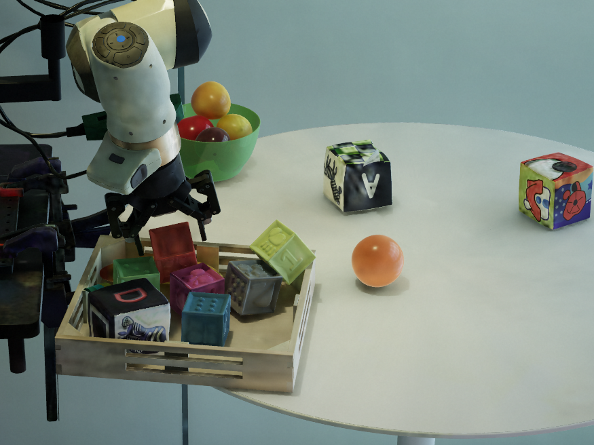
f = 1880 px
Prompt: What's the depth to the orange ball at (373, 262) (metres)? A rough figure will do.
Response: 2.5

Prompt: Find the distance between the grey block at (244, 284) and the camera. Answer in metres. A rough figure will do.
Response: 2.5

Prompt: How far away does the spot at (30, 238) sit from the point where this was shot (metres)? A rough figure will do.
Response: 2.7

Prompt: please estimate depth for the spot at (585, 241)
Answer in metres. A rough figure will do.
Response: 2.7

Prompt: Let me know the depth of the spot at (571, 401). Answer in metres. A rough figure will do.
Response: 2.3

